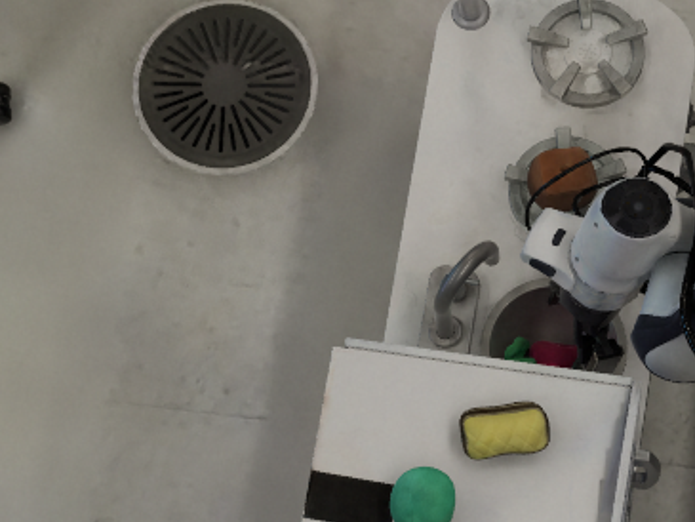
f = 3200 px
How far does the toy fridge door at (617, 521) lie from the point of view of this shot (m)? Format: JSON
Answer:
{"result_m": 3.09}
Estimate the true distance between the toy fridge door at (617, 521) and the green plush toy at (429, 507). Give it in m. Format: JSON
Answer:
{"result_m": 0.18}
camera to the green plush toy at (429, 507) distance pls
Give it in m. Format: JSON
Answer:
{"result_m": 3.09}
